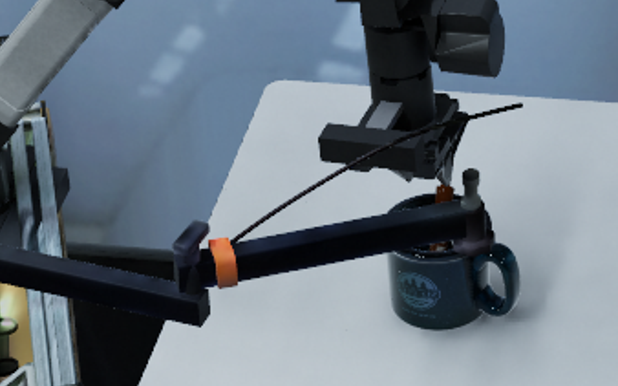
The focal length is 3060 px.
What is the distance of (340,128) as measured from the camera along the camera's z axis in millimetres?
2716

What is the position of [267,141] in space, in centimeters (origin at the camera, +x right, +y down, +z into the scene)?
(-4.3, -5.3, 317.6)

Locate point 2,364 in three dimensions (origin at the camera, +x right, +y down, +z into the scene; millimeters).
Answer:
(-284, 159, 2836)

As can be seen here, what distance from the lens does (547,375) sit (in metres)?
2.832

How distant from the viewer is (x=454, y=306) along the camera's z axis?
2.879 metres

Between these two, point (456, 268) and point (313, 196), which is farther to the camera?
point (313, 196)

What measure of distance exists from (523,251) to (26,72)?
0.520 m

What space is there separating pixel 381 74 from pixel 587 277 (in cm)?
35.2

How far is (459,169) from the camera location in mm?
3112

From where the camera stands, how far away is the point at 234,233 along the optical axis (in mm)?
3048

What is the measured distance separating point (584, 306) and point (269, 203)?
14.16 inches

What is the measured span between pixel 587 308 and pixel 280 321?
0.292 metres

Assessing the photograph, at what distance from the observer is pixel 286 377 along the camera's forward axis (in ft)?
9.370

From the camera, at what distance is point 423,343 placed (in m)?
2.885

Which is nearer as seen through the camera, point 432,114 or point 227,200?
point 432,114

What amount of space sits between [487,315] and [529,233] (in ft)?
0.448

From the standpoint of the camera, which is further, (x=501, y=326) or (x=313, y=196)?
(x=313, y=196)

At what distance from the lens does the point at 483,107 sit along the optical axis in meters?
3.201

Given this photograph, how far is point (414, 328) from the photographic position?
2.904 metres

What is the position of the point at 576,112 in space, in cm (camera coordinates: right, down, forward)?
(27.8, -8.4, 318.1)

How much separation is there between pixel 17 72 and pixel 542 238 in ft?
1.788
